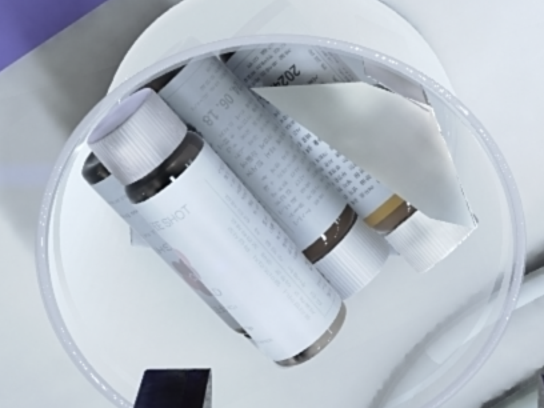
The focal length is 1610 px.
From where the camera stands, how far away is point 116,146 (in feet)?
1.26

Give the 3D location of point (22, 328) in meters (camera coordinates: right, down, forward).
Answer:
(-0.075, 0.037, 0.483)

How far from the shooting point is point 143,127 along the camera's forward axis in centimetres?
38.4

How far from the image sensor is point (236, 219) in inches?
15.48

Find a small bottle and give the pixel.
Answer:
(246, 278)

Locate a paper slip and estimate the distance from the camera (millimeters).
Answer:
[408,148], 396 millimeters

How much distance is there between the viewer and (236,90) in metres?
0.41

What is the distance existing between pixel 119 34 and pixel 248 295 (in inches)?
3.48

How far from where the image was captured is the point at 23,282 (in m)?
0.47

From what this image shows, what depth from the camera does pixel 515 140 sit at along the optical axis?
0.46m

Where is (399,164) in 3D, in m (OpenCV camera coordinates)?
(0.032, -0.010, 0.397)

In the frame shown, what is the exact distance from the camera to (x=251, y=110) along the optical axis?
40.6 centimetres

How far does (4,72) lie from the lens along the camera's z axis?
1.459 ft
